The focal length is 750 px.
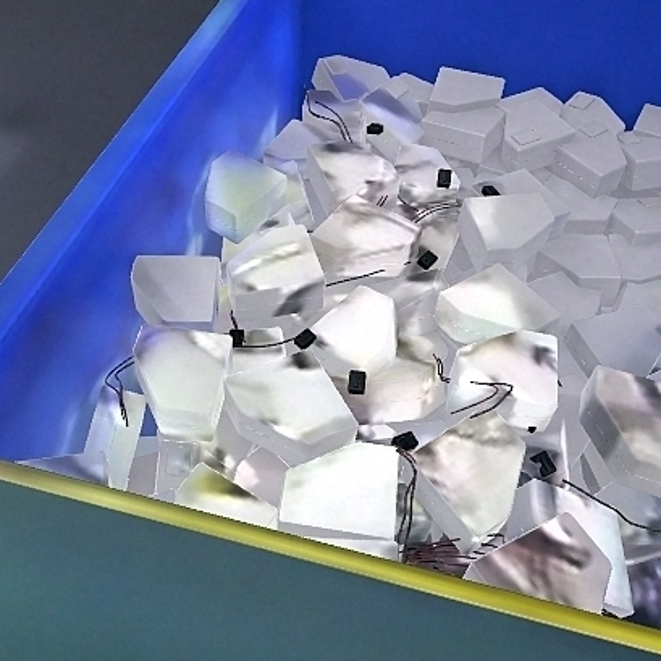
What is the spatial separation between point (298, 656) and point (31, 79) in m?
1.700

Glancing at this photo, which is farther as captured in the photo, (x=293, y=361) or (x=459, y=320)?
(x=459, y=320)

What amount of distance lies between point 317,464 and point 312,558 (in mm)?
188

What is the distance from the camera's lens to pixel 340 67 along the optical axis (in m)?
0.593

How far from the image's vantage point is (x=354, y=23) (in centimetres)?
61.7

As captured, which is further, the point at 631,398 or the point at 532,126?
the point at 532,126

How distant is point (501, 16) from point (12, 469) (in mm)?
539

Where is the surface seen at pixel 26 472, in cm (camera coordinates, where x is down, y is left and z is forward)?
(3.2, 6.8, 16.5)

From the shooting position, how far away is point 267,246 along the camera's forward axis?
0.424m

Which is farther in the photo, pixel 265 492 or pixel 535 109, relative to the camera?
pixel 535 109

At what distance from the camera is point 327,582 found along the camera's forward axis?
155 millimetres

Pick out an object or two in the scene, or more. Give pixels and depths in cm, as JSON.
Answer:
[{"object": "white faceted block", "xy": [265, 395], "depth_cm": 35.5}, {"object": "off-white angular block", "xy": [480, 484], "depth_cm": 34.4}]

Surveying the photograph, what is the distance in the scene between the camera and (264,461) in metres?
0.402

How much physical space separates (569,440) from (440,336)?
0.094m

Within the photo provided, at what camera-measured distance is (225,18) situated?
473 mm

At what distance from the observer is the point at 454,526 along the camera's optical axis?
34.1 centimetres

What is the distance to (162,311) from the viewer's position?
1.270ft

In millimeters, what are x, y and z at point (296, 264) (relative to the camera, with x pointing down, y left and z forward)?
(-37, 19, 416)
